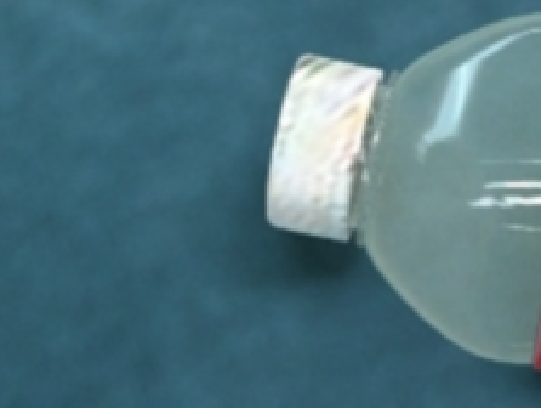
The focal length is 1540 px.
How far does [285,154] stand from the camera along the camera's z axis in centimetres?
31.5

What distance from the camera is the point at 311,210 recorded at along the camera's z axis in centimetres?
32.0

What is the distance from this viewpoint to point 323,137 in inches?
12.35

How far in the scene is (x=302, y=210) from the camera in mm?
320

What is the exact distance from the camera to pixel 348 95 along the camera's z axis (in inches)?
12.46

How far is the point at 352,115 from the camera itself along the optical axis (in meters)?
0.314

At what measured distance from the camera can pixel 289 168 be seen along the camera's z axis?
0.316 meters
